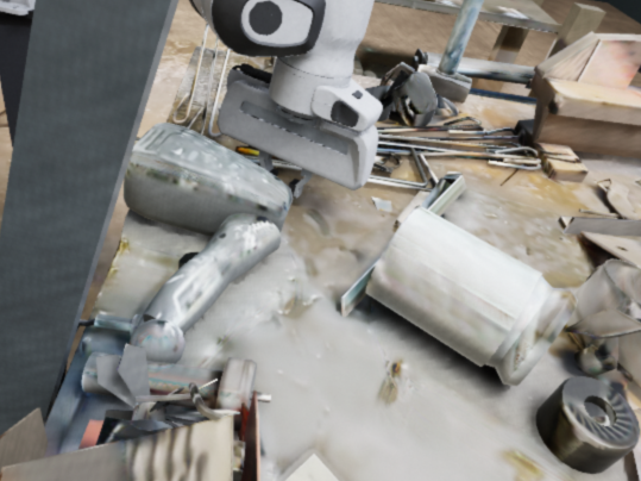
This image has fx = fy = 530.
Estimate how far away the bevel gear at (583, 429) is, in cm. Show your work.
Real size: about 8.2 cm
Edges: (556, 457), (620, 394)
Size in the image = sqrt((620 - 556)^2 + (457 - 394)^2) = 90 px
Distance from the camera = focal length * real size / size in the image = 530 * 8.2 / 90 = 48.3 cm
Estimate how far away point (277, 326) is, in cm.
53.0
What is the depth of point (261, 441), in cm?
43.7
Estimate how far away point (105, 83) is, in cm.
27.4
